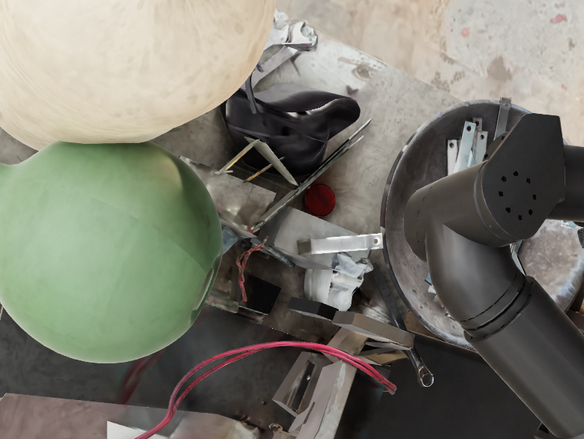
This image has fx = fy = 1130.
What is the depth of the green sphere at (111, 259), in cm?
120.7
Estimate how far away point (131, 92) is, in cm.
100.5
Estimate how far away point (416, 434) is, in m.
1.969
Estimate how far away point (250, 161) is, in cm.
144.2
